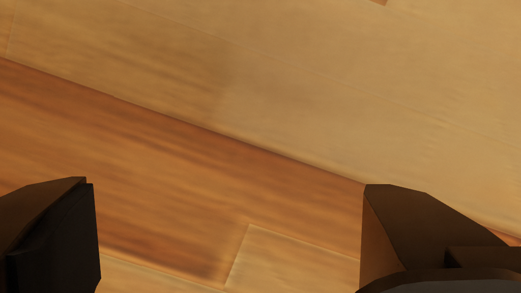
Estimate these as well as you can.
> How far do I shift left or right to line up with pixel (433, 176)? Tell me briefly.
About 6.8 cm right.
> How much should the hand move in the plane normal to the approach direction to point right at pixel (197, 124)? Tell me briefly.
1.6 cm left and 0.1 cm up, roughly.
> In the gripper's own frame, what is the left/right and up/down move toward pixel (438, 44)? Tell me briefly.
6.5 cm right and 2.9 cm up, then it's aligned.
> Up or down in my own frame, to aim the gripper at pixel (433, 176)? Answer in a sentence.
In the gripper's frame, the vertical direction toward pixel (433, 176) is down.
